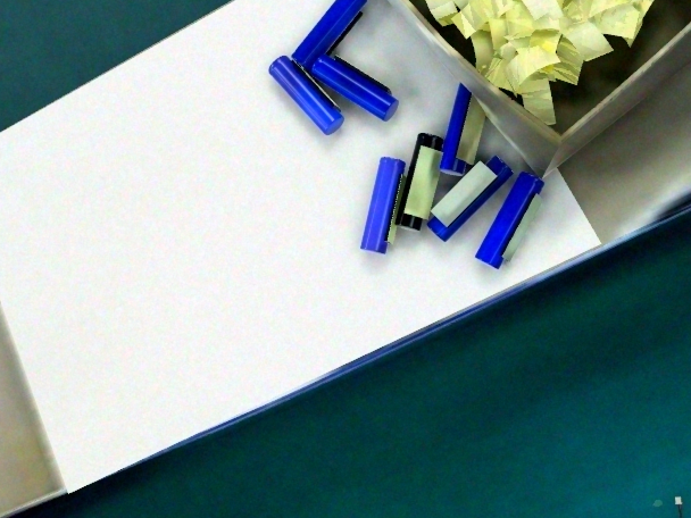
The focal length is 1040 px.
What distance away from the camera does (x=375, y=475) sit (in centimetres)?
73.5

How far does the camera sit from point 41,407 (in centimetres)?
79.8

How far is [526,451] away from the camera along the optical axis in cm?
71.1

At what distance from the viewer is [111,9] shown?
171.6cm

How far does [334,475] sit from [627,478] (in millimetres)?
201

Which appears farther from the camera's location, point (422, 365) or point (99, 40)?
point (99, 40)

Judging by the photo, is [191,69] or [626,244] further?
[191,69]

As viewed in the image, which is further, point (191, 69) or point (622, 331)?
point (191, 69)

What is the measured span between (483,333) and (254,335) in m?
0.17

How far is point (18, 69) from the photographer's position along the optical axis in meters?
1.75

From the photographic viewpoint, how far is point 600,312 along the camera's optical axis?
0.71 metres

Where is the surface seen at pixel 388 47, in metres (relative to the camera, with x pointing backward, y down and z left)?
(-0.759, -0.155, -0.031)

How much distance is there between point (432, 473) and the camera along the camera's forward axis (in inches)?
28.56

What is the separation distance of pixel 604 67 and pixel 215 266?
31.2 centimetres

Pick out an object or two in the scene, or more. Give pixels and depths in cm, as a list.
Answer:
- battery (458, 130): 72.1 cm

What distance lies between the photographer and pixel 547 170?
705mm

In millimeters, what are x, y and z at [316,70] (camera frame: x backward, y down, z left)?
(-753, -137, 21)

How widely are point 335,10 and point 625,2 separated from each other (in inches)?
7.98
